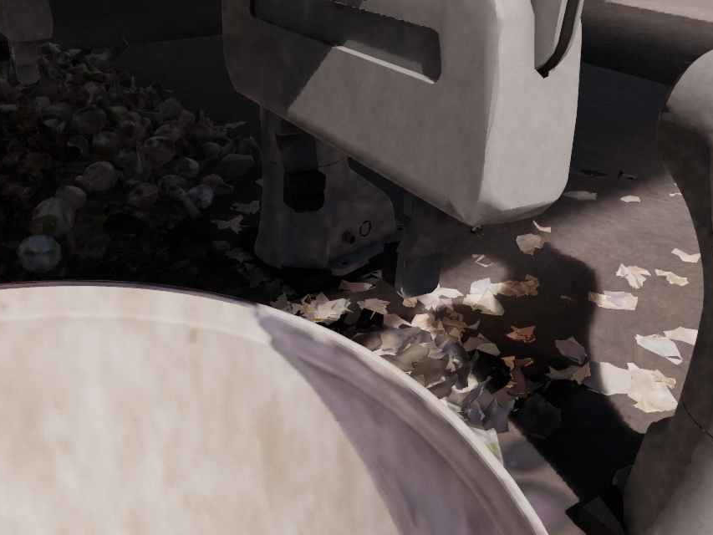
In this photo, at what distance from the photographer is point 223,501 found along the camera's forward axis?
324mm

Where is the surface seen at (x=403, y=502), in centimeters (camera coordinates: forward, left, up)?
(25.7, -1.6, -8.2)

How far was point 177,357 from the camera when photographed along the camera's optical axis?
297mm

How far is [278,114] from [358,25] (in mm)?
74

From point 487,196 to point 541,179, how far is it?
0.066 ft

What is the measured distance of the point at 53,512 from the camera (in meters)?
0.329

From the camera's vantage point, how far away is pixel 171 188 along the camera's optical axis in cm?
114.7

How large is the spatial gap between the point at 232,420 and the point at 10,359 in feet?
0.298

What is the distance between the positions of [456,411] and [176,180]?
2.089 feet

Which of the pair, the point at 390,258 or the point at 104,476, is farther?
the point at 104,476

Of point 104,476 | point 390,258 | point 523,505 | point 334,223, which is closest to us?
point 523,505

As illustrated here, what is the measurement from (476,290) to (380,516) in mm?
718

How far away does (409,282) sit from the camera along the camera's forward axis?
0.278m

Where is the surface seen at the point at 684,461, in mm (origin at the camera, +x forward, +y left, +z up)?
(536, -240, -142)

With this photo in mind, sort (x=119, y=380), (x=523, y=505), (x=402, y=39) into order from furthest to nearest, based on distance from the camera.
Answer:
(x=119, y=380)
(x=402, y=39)
(x=523, y=505)

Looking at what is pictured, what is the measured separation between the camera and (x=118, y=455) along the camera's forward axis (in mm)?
321

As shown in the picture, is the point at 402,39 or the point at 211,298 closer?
the point at 402,39

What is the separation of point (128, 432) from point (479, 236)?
2.823 ft

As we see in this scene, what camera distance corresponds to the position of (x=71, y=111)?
126.4 cm

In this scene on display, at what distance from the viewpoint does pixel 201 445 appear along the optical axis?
1.032 feet

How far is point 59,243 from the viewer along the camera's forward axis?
1005mm

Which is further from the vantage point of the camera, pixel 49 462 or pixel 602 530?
pixel 602 530

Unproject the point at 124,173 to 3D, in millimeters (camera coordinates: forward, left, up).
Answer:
(1128, 355, 144)
